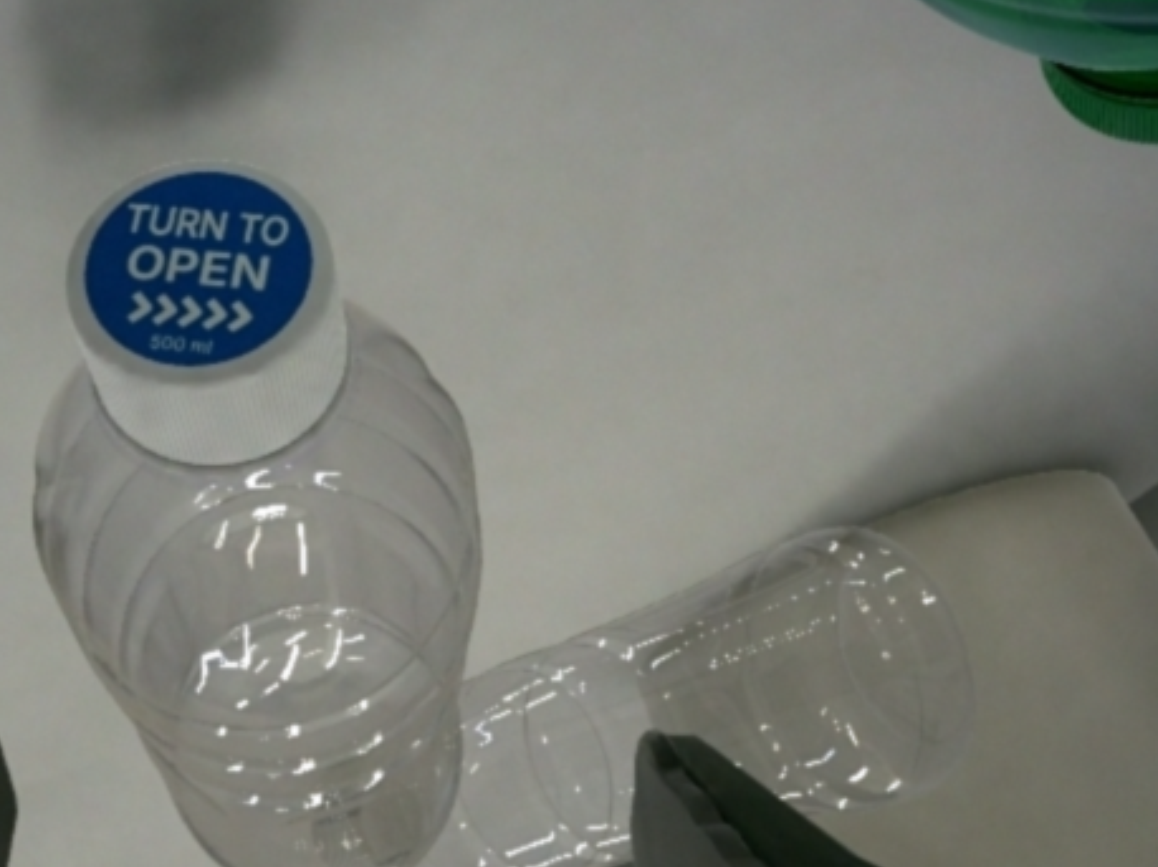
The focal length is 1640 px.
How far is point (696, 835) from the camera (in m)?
0.119
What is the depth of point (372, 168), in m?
0.225
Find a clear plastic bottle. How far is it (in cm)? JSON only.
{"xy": [309, 620], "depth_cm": 20.4}
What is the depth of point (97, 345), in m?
0.173
